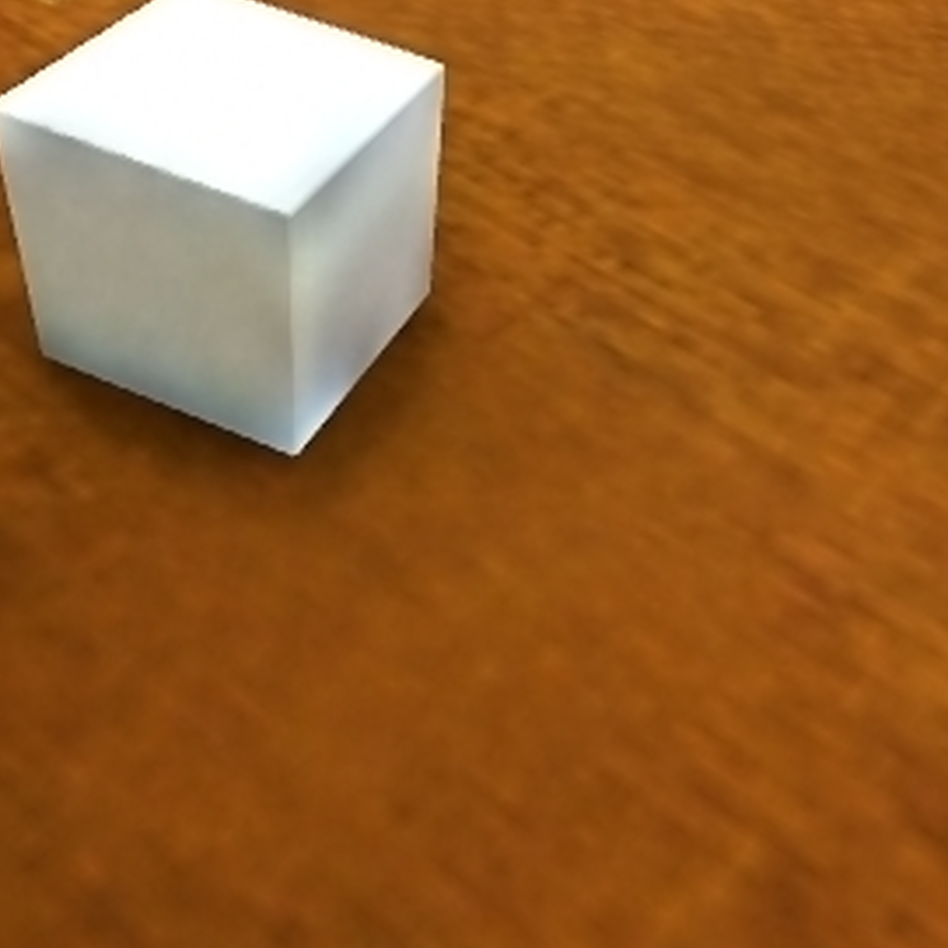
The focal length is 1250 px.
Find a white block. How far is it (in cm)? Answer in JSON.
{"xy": [222, 299], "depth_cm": 9.1}
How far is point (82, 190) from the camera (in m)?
0.09
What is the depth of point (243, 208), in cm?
8.5
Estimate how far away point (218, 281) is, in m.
0.09
